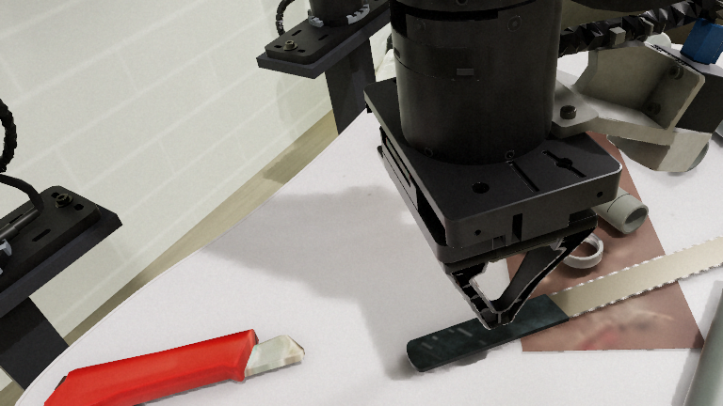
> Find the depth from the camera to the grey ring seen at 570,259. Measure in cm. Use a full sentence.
The camera is 34.2 cm from the grey ring seen at 570,259.
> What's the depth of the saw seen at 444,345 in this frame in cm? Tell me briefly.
About 31.3 cm from the camera.
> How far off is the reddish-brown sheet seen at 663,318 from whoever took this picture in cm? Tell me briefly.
Somewhere near 31.0 cm.
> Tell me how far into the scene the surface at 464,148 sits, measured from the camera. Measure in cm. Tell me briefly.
Its depth is about 19.9 cm.
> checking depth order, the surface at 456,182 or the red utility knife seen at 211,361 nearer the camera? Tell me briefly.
The surface at 456,182 is closer to the camera.
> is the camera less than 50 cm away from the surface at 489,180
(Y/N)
Y
